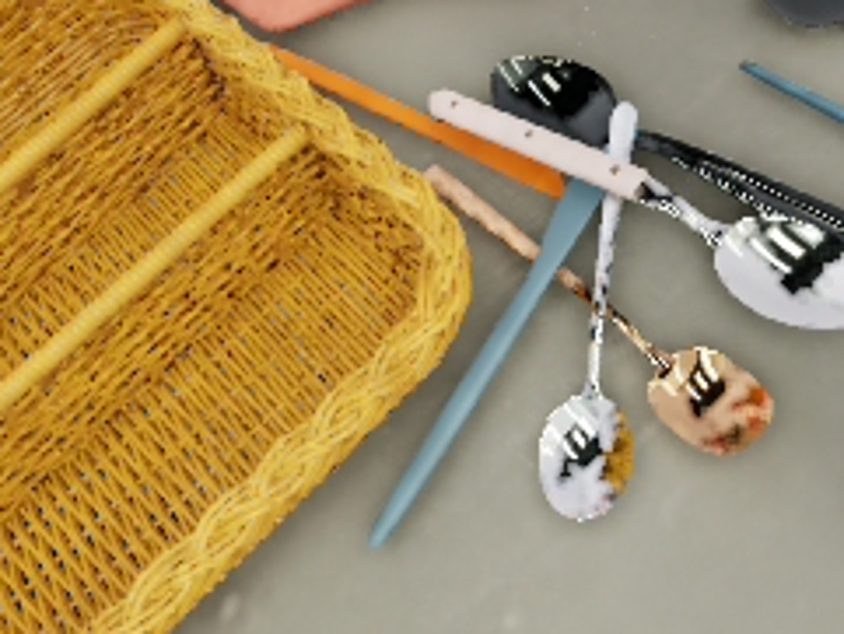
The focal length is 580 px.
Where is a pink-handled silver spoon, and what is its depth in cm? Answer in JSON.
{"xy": [789, 274], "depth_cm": 21.3}
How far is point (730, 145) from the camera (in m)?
0.245
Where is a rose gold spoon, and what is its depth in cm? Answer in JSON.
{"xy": [712, 422], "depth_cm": 20.6}
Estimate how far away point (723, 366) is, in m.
0.209
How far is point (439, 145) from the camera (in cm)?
27.0
